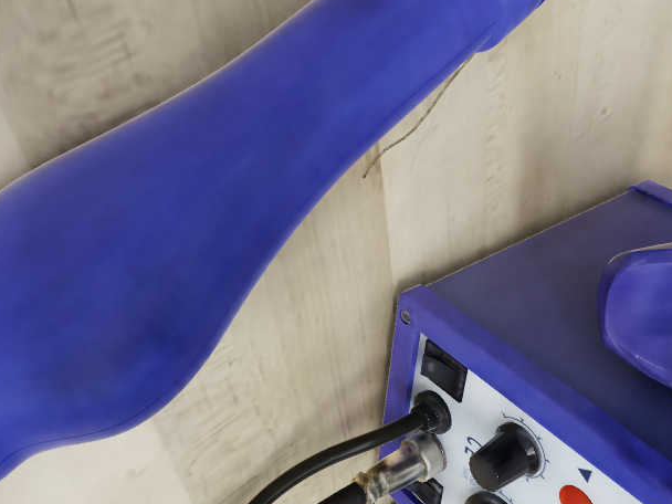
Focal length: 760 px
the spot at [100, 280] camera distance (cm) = 13.0
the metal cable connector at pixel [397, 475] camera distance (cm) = 26.4
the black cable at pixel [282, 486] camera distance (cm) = 25.8
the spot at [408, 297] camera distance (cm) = 25.7
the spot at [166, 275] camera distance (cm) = 13.3
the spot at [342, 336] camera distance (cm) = 26.1
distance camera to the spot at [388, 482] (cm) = 26.3
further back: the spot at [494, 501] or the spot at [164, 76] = spot at [494, 501]
